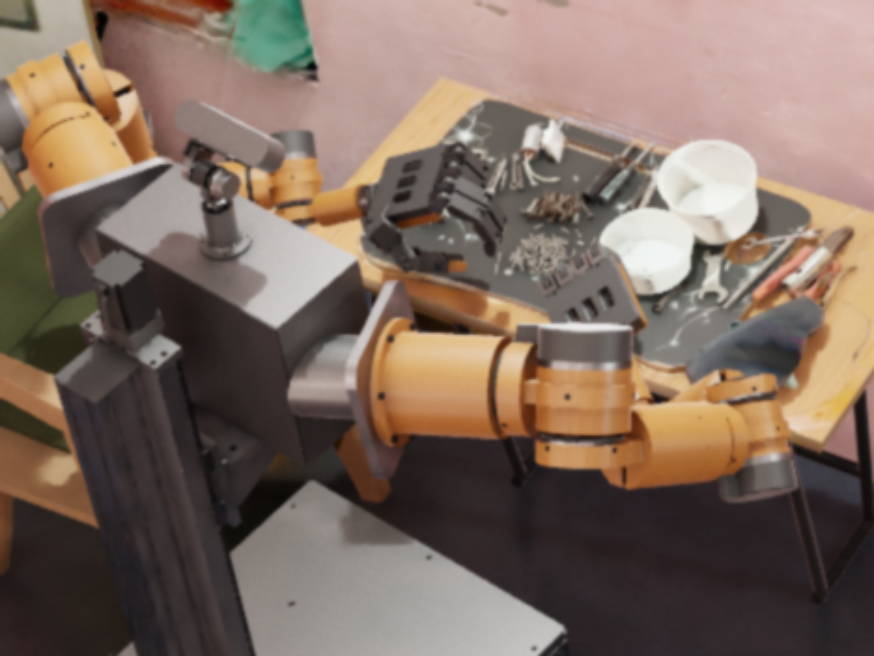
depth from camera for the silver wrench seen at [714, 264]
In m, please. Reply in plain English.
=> Roughly 4.60 m.
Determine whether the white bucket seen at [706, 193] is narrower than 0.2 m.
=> Yes
